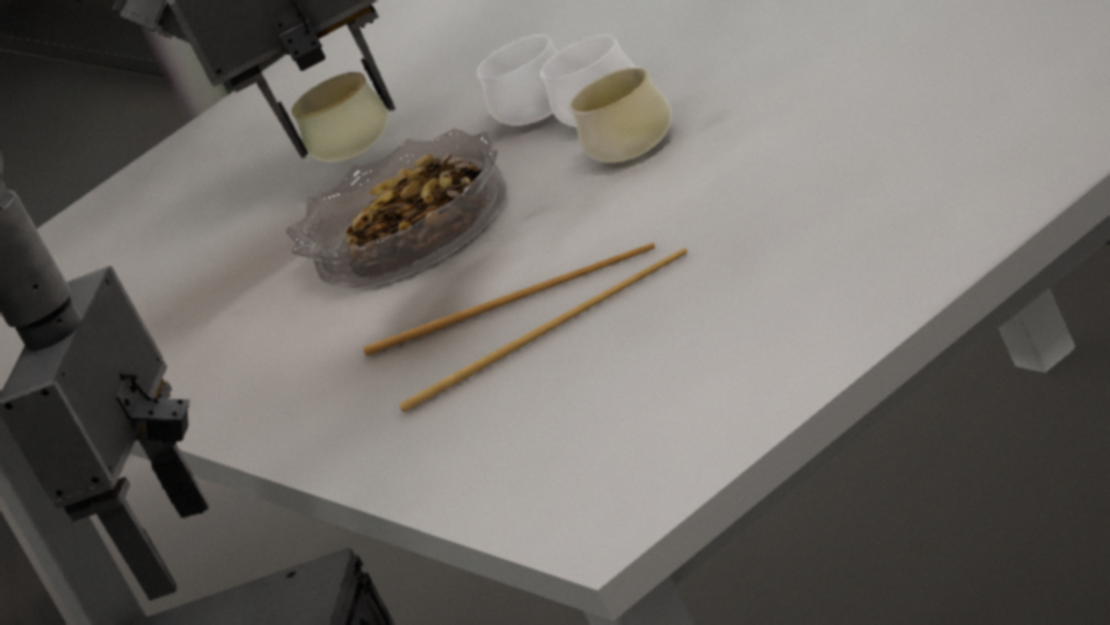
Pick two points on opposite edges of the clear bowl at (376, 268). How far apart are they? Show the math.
True size ~ 16.7 cm
Edge pixels: (308, 257), (495, 163)
Size in the image = sqrt((495 - 308)**2 + (257 - 163)**2) = 209 px
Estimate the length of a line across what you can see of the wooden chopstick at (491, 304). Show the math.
True size ~ 24.2 cm
Edge pixels: (364, 351), (654, 245)
Size in the image = sqrt((654 - 364)**2 + (351 - 245)**2) = 309 px
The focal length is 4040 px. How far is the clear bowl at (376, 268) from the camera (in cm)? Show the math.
Depth = focal length * true size / size in the image = 4040 * 16.7 / 209 = 322.8 cm
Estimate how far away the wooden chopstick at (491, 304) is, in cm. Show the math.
Depth = focal length * true size / size in the image = 4040 * 24.2 / 309 = 316.4 cm
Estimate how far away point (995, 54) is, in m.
3.084
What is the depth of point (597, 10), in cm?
355.2
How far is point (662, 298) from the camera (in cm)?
296.3
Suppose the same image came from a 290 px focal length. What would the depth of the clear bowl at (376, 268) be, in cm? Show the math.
Depth = focal length * true size / size in the image = 290 * 16.7 / 209 = 23.2 cm
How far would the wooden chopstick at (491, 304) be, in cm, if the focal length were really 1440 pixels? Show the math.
Depth = focal length * true size / size in the image = 1440 * 24.2 / 309 = 112.8 cm
